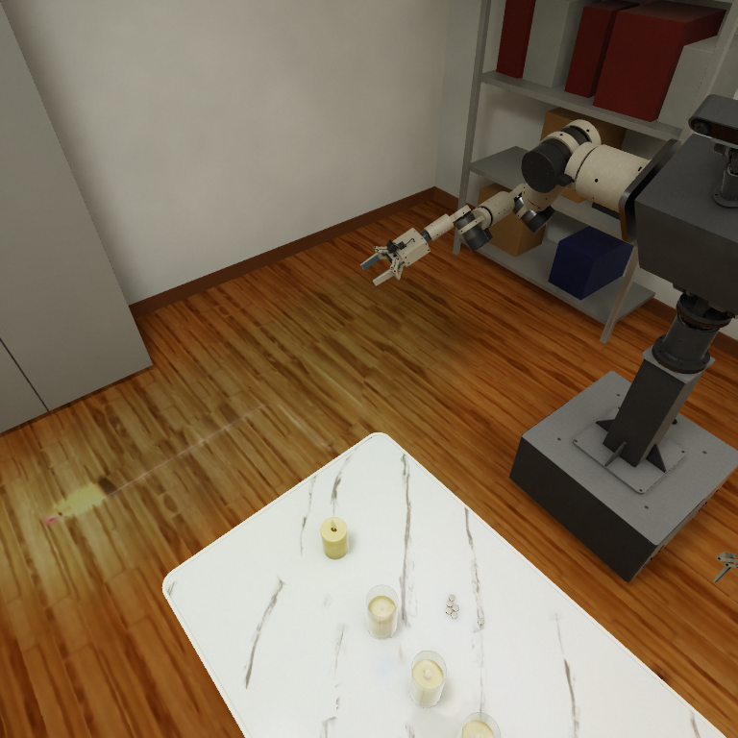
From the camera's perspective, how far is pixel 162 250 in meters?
2.577

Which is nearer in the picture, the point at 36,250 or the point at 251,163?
the point at 36,250

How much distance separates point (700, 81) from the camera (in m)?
1.793

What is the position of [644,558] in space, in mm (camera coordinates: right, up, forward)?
(798, -550, 1516)

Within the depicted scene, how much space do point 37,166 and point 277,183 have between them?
128.0 cm

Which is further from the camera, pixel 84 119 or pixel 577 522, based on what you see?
pixel 84 119

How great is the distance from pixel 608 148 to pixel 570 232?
5.801ft

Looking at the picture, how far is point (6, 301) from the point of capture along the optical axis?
72.20 inches

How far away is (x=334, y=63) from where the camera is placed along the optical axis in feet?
8.515

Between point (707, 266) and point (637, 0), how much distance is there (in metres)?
1.702

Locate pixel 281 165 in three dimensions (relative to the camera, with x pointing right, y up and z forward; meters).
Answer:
(-0.458, 1.058, 2.723)

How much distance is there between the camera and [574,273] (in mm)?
2518

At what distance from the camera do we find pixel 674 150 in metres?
1.083

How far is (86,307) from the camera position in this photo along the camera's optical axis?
6.638 feet

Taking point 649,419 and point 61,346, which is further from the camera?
point 61,346

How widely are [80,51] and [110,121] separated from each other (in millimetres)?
256

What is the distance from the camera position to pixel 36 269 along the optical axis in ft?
6.033
